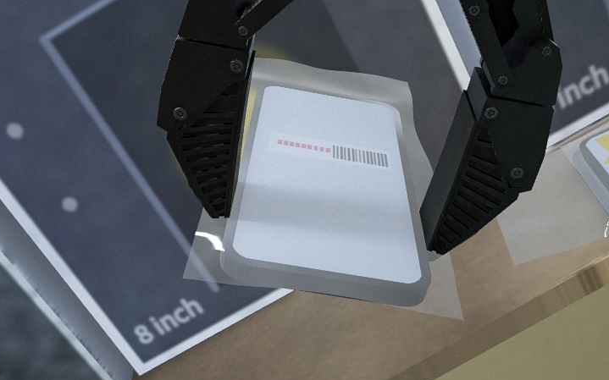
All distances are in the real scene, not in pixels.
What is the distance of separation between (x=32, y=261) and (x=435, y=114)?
0.913 ft

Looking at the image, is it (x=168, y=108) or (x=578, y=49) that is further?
(x=578, y=49)

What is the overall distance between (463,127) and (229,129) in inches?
3.34

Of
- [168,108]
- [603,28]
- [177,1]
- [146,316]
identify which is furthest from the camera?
[146,316]

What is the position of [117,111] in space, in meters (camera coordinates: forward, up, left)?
(0.398, 0.048, 0.114)

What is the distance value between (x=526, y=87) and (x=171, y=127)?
0.401 ft

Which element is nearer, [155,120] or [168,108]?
[168,108]

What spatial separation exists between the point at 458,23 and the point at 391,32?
0.066 metres

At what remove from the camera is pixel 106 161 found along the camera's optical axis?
40.8 centimetres

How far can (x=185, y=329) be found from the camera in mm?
455

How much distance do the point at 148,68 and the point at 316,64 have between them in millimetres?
101

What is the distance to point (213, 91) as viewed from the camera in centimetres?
22.3

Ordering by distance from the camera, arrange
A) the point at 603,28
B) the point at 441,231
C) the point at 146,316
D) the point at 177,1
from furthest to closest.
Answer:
1. the point at 146,316
2. the point at 603,28
3. the point at 177,1
4. the point at 441,231

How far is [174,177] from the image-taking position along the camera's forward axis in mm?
416

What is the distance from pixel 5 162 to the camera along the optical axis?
0.403m

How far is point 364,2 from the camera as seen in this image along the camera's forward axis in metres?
0.389

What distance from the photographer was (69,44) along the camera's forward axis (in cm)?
38.2

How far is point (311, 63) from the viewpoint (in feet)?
1.308

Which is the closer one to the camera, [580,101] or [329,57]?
[329,57]

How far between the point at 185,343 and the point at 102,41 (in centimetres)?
21.2

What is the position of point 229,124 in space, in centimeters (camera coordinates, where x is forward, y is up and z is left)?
(22.9, 2.3, 2.6)

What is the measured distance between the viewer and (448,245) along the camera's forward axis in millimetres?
256

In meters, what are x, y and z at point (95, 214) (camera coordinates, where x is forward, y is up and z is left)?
(0.420, -0.016, 0.134)
